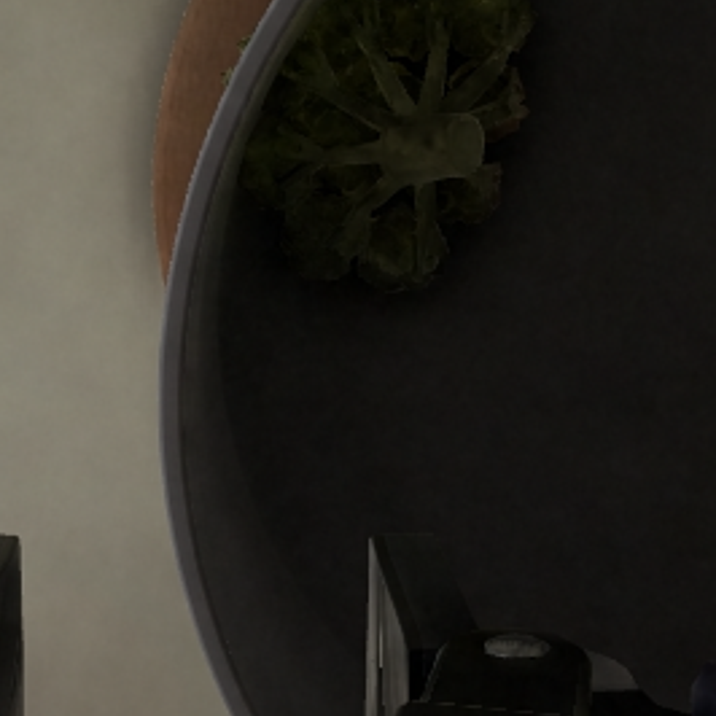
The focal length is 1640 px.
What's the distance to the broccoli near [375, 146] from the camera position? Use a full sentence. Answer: The estimated depth of the broccoli near [375, 146] from the camera is 29.4 centimeters.
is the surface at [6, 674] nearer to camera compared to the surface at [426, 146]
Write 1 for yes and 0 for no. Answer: 1
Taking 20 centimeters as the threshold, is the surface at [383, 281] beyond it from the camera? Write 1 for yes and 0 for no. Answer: 1
